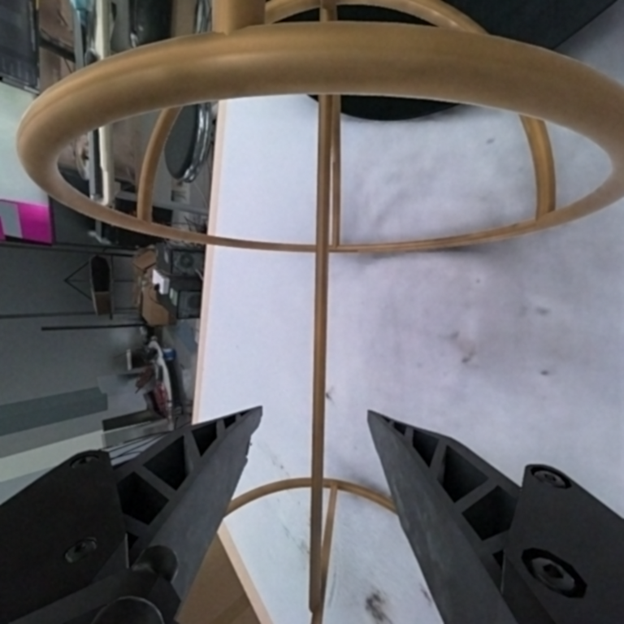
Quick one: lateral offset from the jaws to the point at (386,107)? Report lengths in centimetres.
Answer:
right 4.4
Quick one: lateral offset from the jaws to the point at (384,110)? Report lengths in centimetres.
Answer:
right 4.3
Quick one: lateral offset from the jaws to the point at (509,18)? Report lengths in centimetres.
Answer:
right 8.0
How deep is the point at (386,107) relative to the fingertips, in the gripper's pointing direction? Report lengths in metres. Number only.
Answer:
0.073
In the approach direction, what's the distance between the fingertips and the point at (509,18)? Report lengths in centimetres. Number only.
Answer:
1.5
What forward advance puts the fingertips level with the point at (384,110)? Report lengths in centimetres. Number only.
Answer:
7.4
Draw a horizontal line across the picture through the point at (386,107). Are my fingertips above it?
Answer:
no
